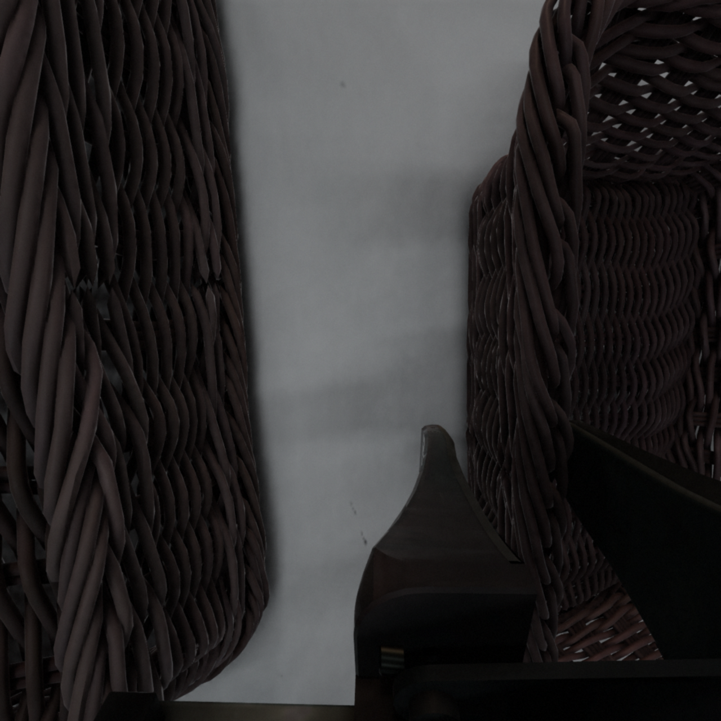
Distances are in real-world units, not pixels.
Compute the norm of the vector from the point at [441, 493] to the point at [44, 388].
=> In the real scene, the point at [441, 493] and the point at [44, 388] are separated by 81mm, point to point.
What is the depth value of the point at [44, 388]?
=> The point at [44, 388] appears at a camera distance of 64mm.
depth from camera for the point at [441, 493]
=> The camera depth at the point at [441, 493] is 76mm.
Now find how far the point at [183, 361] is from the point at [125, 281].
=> The point at [125, 281] and the point at [183, 361] are 26mm apart.
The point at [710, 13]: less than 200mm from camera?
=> Yes.
